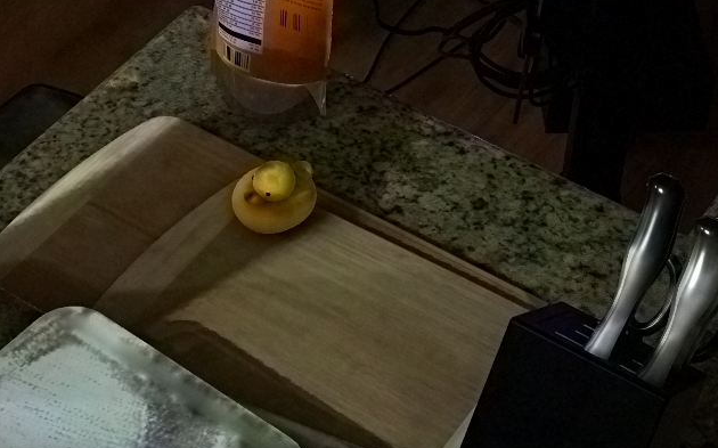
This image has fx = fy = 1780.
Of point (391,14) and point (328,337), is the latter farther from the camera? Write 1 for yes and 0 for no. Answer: 0
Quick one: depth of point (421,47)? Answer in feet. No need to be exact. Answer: Around 10 feet.
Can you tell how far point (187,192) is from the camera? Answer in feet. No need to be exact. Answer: Around 5 feet.
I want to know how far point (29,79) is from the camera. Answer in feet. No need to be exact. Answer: Around 10 feet.
